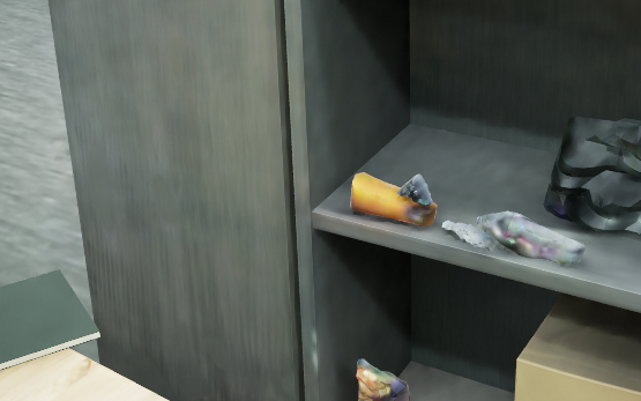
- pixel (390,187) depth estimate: 4.7 feet
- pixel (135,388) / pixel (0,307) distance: 0.8 feet
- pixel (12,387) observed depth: 4.5 feet
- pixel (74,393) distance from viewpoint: 4.5 feet
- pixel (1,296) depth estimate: 5.0 feet
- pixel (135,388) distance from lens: 4.5 feet
